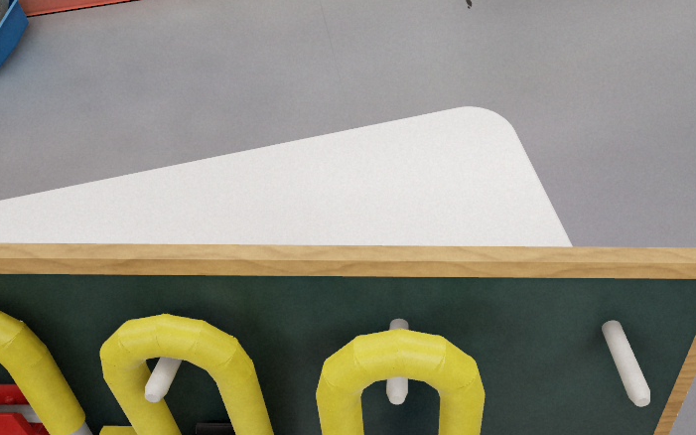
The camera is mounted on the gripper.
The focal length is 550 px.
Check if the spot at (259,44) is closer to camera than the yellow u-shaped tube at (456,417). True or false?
False
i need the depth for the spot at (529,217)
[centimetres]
40.6 cm
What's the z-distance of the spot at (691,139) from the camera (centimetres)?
143.5 cm
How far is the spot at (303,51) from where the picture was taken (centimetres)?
176.7 cm
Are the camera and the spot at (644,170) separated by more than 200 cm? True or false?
False
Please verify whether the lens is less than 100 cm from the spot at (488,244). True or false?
True
